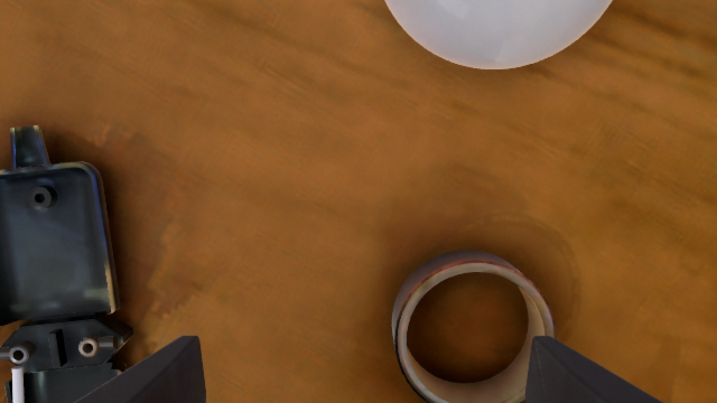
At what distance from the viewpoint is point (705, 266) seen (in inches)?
7.54

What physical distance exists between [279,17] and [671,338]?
5.72 inches

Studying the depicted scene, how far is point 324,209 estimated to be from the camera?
19.1 cm

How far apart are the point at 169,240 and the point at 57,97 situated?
0.166 feet

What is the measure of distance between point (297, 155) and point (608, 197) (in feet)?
0.29

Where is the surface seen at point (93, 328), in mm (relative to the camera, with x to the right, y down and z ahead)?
(-74, 35, 185)

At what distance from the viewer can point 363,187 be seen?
190 millimetres

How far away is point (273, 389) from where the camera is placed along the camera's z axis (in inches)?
7.69

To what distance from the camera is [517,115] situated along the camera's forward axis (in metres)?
0.19

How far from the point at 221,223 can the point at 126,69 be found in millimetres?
50

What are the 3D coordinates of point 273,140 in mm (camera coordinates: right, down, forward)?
(-24, -17, 189)

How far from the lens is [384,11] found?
0.18 meters

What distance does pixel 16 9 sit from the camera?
0.19 m

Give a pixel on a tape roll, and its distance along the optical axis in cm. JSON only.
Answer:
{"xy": [422, 381], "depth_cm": 18.0}

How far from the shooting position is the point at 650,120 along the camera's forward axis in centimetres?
18.8
